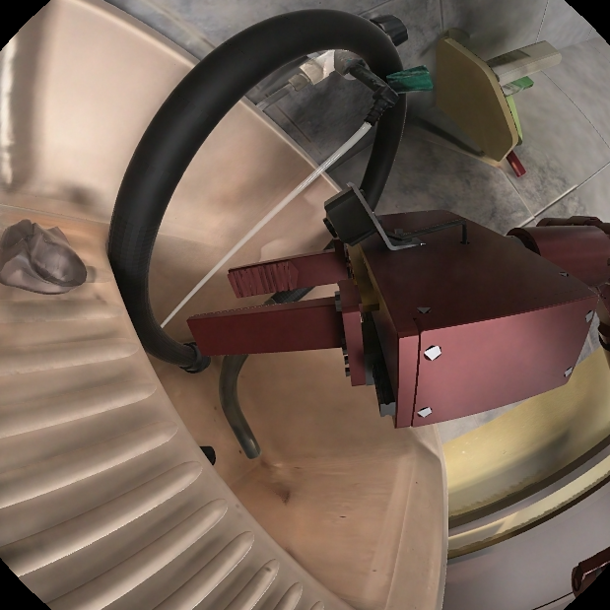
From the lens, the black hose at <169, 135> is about 11.5 centimeters away.
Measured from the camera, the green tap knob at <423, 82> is 18.0 centimeters away.
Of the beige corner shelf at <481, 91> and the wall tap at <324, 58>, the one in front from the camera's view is the wall tap.
